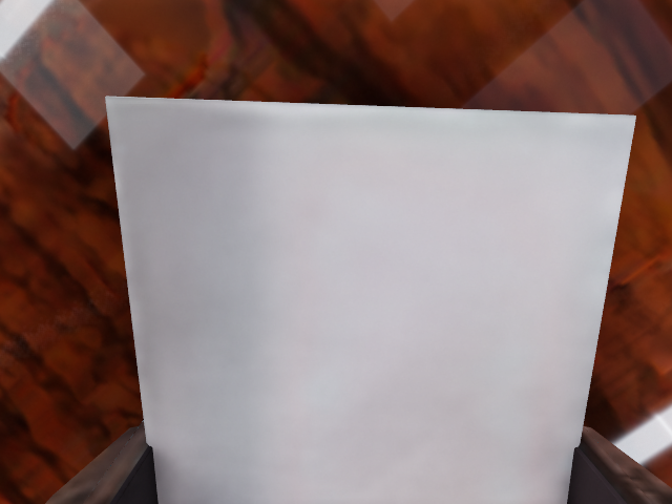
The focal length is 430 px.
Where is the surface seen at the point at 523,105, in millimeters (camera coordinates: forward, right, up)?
(127, 55, 43)

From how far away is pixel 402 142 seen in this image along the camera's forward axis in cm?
7.7

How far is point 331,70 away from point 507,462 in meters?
0.112

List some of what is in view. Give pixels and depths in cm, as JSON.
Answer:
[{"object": "white rectangular block", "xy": [454, 294], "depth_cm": 8.3}]

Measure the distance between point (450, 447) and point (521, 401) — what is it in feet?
0.057

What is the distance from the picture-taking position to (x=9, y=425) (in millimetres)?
160

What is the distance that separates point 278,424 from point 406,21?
0.372 ft

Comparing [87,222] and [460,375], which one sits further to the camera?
[87,222]

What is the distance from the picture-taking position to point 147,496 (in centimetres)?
8.8

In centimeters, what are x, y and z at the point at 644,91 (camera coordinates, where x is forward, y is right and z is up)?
(12.5, 8.9, 4.6)

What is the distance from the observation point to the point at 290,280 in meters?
0.083

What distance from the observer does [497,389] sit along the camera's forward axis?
87 millimetres

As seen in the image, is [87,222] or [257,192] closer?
[257,192]

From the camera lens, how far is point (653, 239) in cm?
13.2

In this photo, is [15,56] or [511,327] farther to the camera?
[15,56]

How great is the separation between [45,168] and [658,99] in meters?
0.190

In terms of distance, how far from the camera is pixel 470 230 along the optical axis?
0.265 feet

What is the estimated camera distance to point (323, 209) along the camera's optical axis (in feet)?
0.262
